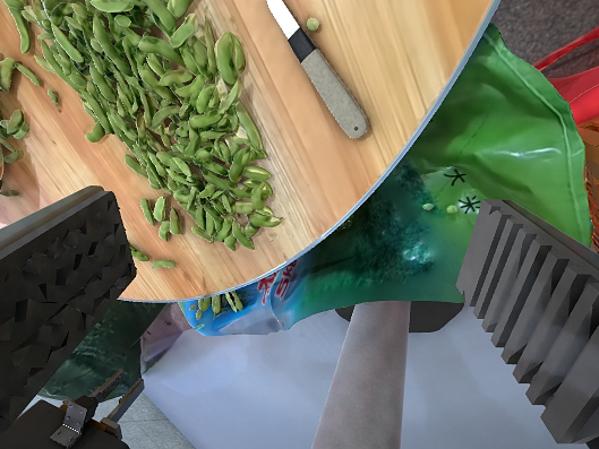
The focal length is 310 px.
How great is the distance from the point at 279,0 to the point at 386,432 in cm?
71.4

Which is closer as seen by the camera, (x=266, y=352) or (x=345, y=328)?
(x=345, y=328)

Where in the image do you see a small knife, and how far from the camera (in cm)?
(336, 102), 27.8 cm

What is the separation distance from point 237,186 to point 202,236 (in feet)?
0.338

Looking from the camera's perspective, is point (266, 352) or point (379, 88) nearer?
point (379, 88)

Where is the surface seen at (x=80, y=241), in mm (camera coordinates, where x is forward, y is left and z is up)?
(60, 40, -3)

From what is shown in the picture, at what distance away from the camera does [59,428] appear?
402mm

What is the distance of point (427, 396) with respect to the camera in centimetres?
138.6

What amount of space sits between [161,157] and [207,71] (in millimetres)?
102

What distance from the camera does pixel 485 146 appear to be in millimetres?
335

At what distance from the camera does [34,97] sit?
0.422 m

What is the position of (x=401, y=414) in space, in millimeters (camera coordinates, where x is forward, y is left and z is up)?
(668, -228, -424)

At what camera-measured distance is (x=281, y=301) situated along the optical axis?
50.4 centimetres

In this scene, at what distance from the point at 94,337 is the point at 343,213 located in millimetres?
1520

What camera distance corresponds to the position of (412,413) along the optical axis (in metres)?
1.466

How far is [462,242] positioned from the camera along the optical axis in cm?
45.5

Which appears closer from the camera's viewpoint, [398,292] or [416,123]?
[416,123]

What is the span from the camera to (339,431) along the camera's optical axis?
59.4cm
